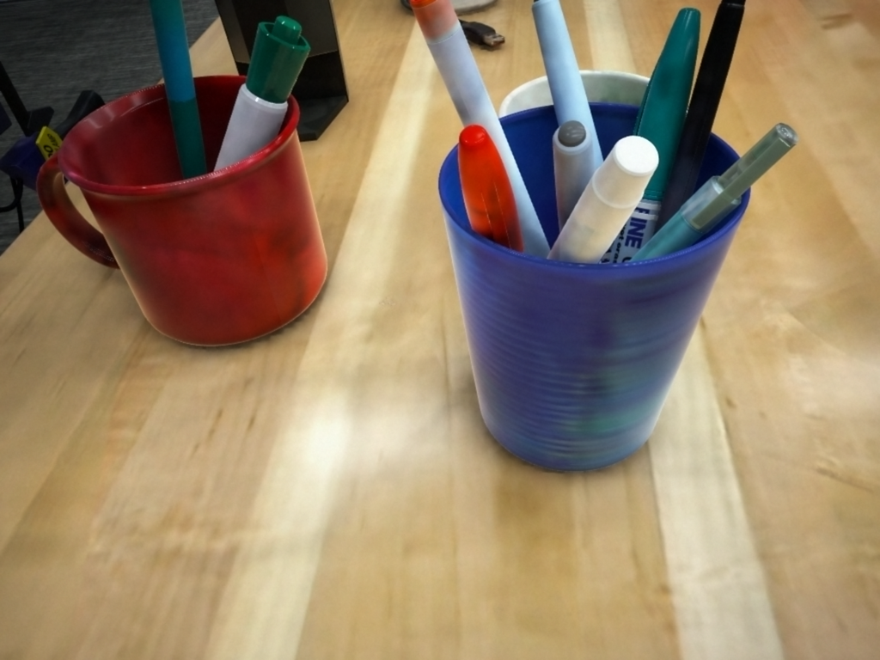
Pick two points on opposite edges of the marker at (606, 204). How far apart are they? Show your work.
Physical size ≈ 1.1 cm
Opposite edges: (583, 191), (628, 217)
Size in the image = √((628 - 583)² + (217 - 191)²) = 52 px
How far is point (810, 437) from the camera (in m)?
0.227
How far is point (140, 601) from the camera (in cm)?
20.4
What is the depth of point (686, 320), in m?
0.177
